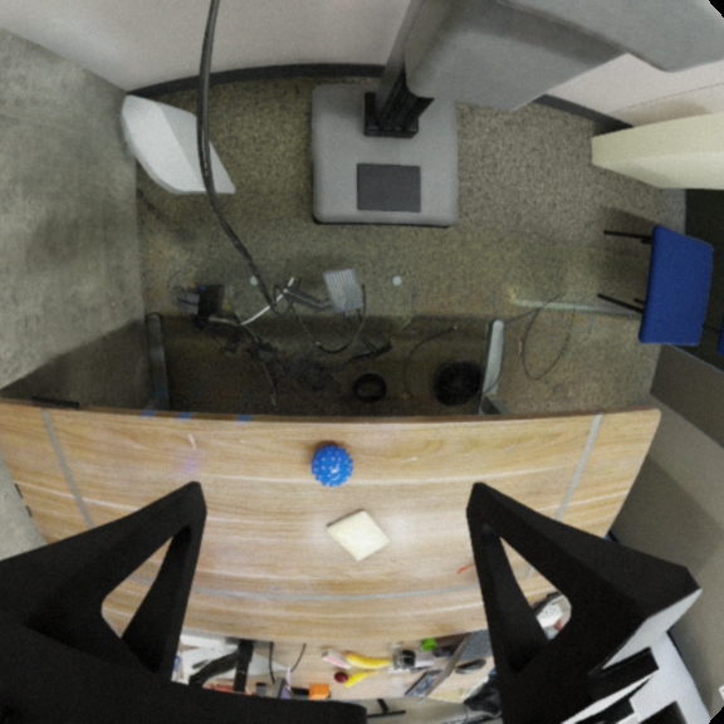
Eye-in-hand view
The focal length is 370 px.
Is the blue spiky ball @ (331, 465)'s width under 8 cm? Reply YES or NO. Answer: YES
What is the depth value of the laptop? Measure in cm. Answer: ~85.2 cm
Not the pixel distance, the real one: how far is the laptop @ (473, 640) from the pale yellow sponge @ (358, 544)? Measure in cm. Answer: ~72.5 cm
